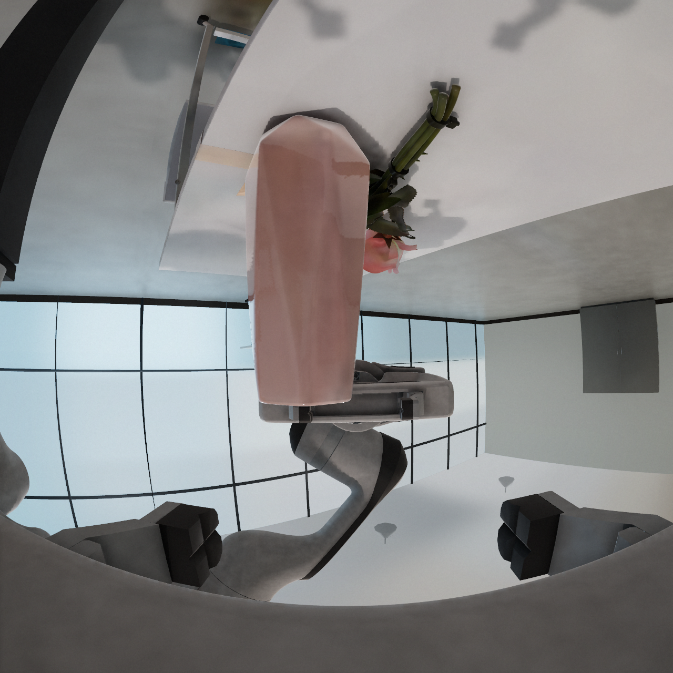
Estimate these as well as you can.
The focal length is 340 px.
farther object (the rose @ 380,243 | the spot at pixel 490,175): rose @ 380,243
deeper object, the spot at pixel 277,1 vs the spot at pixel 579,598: spot at pixel 277,1
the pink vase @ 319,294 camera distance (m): 0.189
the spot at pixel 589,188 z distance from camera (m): 0.271
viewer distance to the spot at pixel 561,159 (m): 0.231
